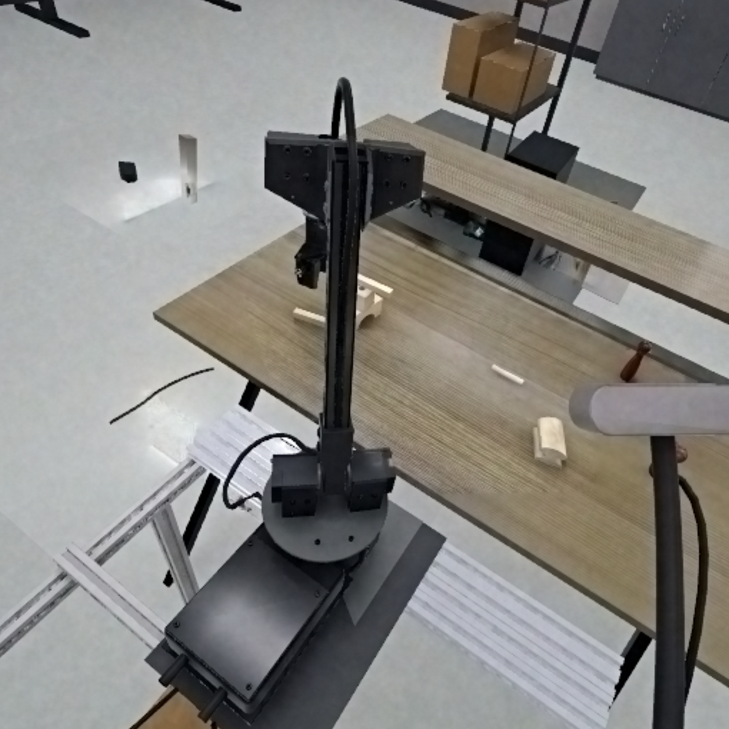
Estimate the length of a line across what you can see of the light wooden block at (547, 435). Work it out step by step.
Physical size: about 5.9 cm
Endpoints: (545, 417), (551, 465)
Size in the image = sqrt((551 - 545)^2 + (465 - 417)^2) = 48 px
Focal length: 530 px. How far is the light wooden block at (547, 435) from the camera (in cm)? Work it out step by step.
Distance = focal length * physical size / size in the image = 530 * 5.9 / 48 = 65.1 cm
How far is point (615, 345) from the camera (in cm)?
83.2
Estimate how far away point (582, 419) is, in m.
0.262
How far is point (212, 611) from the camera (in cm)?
42.1
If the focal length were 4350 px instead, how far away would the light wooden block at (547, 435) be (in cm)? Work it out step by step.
Distance = focal length * physical size / size in the image = 4350 * 5.9 / 48 = 534.7 cm
